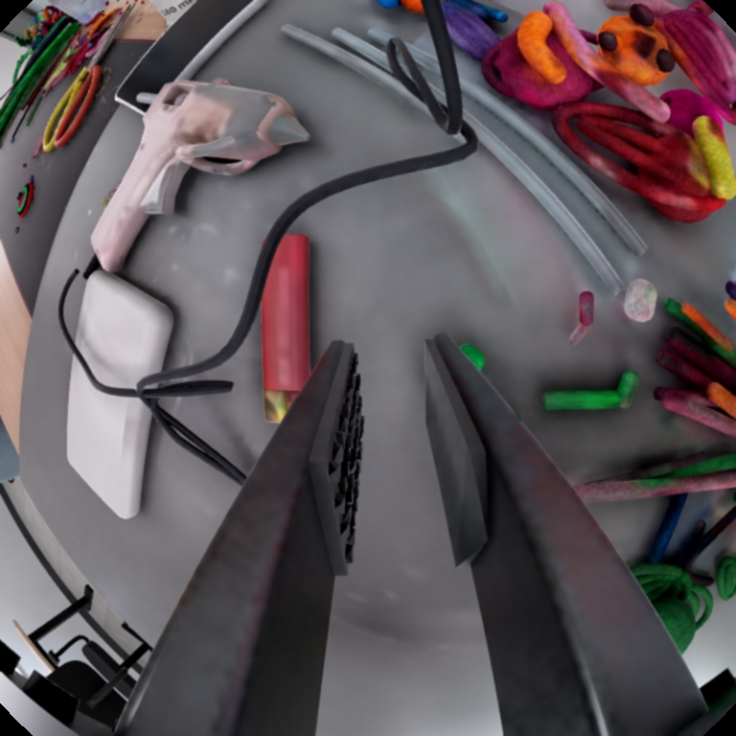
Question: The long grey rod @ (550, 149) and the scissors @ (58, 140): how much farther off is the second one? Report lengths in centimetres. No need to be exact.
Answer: 8 centimetres.

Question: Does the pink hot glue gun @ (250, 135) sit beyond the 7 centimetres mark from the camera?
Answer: Yes

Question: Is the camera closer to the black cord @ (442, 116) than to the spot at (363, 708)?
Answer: Yes

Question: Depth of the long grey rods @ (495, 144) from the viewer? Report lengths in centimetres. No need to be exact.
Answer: It's about 11 centimetres away.

